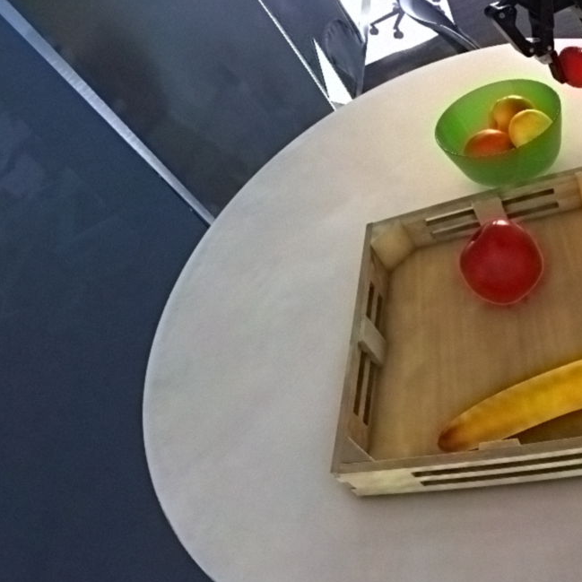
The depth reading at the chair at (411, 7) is one hundred thirty-six centimetres.
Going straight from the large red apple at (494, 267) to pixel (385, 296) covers sixteen centimetres.
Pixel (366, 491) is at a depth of forty-six centimetres.
